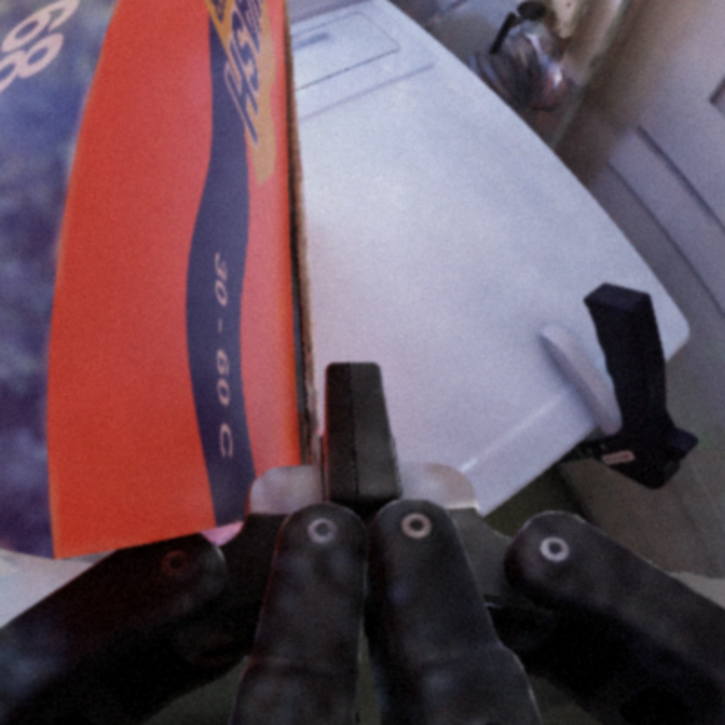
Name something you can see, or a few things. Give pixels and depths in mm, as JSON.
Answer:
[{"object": "rectangular lid", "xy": [323, 53], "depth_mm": 441}, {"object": "cardboard detergent box", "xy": [131, 350], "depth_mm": 46}]

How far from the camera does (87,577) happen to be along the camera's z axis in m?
0.052

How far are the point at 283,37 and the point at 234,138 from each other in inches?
4.37

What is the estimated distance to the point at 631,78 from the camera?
44.8cm

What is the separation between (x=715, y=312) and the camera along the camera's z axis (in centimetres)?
53.1

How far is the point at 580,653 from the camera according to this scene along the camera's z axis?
0.218ft

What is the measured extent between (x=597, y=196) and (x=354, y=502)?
69.2cm

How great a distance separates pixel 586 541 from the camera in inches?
2.38

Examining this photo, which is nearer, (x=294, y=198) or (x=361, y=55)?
(x=294, y=198)

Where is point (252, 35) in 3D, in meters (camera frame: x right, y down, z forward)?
(-0.029, -0.091, 0.115)

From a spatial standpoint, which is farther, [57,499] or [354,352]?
[354,352]

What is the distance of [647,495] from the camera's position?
887mm

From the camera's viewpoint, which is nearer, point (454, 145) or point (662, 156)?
point (454, 145)

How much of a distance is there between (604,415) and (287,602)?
34.2 centimetres

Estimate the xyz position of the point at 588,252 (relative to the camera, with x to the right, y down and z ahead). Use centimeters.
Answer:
(19.7, -9.2, 39.5)

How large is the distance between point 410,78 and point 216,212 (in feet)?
1.473

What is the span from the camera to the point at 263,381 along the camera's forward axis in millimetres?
102

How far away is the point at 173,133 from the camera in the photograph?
0.061m
